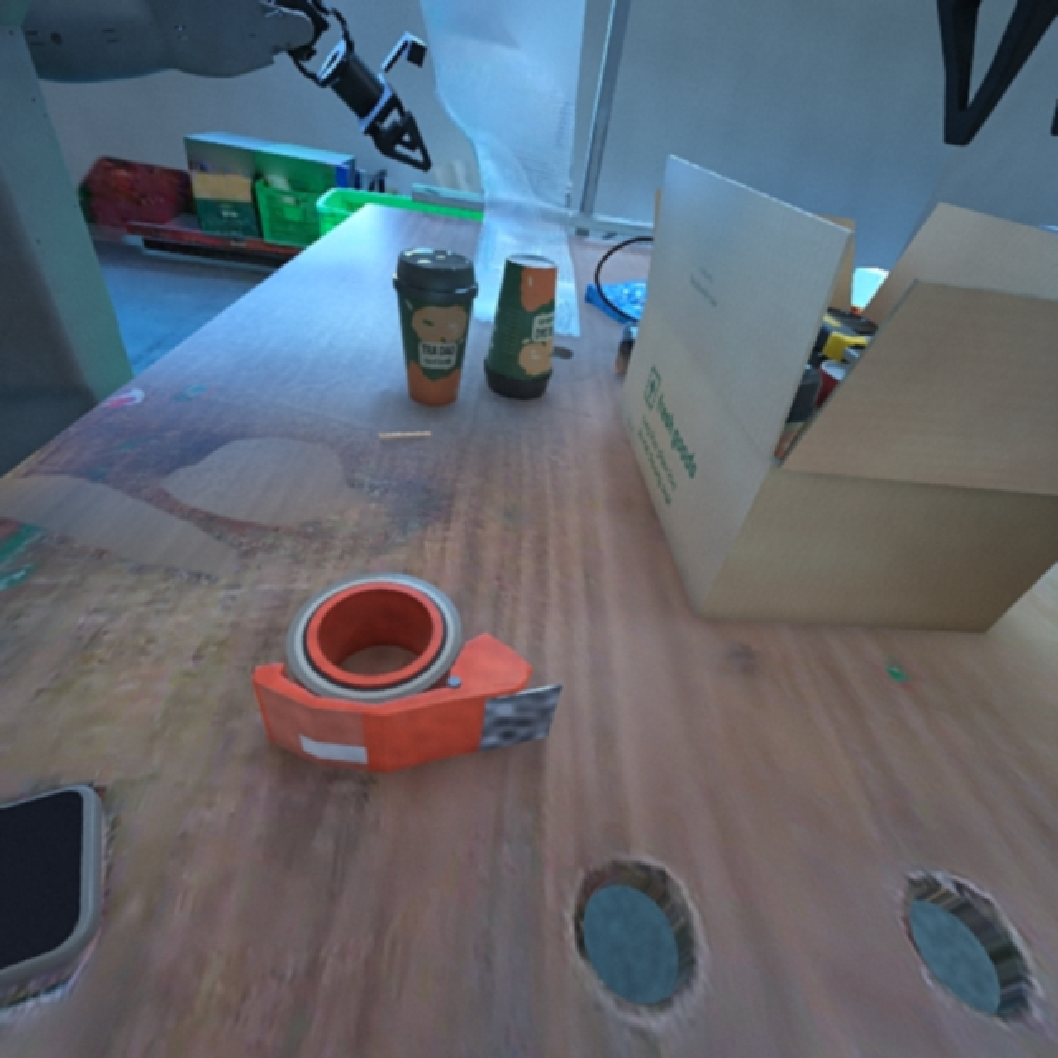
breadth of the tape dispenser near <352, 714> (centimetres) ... 12.5
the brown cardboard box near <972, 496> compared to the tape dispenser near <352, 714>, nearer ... tape dispenser
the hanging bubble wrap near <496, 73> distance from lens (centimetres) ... 125.6
